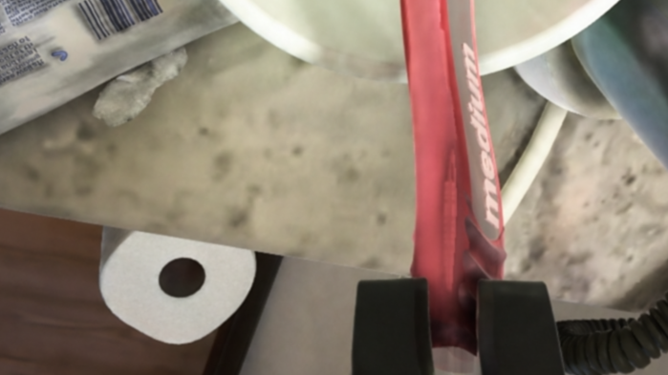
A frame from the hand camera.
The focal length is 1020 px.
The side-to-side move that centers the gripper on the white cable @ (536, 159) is 1 inch right.
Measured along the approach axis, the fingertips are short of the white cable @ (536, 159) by 5 inches.
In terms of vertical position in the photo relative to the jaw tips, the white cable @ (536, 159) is further up.
